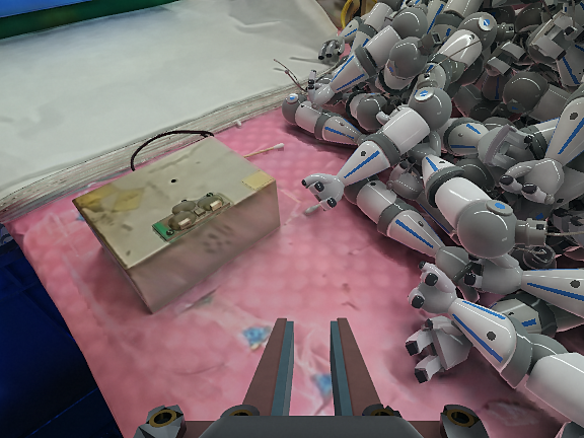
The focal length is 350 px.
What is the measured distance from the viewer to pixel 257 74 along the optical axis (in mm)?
496

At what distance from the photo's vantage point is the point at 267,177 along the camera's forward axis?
0.279 m

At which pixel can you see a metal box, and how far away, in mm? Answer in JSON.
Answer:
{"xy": [218, 193], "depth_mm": 270}

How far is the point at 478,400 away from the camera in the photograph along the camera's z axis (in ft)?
0.678

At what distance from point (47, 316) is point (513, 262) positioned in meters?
0.523

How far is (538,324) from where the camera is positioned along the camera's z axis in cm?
20.9

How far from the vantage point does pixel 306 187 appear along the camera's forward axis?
30.2 centimetres

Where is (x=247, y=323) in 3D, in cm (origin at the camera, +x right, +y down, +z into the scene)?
(-3.1, 7.4, 25.1)

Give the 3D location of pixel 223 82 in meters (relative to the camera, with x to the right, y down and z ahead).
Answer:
(-0.091, -0.184, 0.479)

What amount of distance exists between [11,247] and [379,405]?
44.2cm

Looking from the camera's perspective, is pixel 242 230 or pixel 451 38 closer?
pixel 242 230

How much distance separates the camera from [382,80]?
0.375 metres

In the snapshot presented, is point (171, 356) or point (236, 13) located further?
point (236, 13)

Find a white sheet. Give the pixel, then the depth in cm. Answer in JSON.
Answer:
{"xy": [110, 165], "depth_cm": 38.1}

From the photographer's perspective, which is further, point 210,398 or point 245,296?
point 245,296

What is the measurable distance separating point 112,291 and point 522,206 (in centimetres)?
31.1

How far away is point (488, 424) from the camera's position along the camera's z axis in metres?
0.198

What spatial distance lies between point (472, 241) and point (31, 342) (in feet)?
1.793

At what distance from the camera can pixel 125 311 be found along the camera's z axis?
0.264 meters
